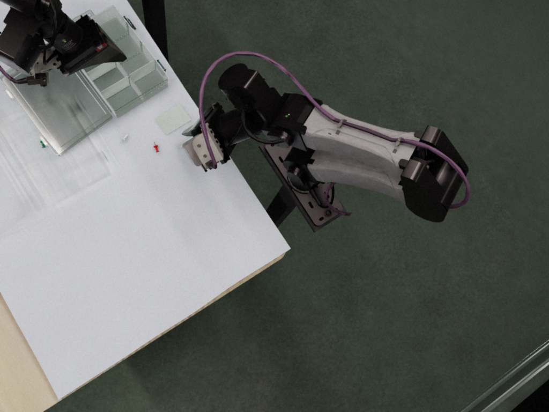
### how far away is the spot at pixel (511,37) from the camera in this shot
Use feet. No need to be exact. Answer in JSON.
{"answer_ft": 7}

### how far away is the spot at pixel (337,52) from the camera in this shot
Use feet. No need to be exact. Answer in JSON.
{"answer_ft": 6}

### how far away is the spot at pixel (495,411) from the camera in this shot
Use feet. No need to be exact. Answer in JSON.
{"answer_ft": 6}

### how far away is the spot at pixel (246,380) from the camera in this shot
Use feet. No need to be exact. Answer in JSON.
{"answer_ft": 5}

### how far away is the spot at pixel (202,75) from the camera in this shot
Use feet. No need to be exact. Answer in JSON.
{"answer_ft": 6}

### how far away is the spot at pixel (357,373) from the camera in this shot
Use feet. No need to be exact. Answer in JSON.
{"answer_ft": 6}

